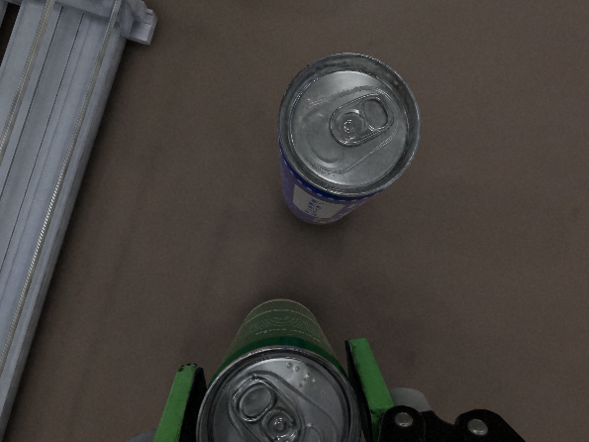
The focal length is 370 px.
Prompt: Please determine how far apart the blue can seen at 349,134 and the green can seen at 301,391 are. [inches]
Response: 3.5 in

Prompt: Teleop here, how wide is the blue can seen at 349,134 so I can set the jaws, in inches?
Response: 2.0 in

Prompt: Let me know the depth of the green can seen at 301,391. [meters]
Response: 0.119 m

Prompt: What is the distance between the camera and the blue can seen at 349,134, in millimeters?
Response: 135 mm

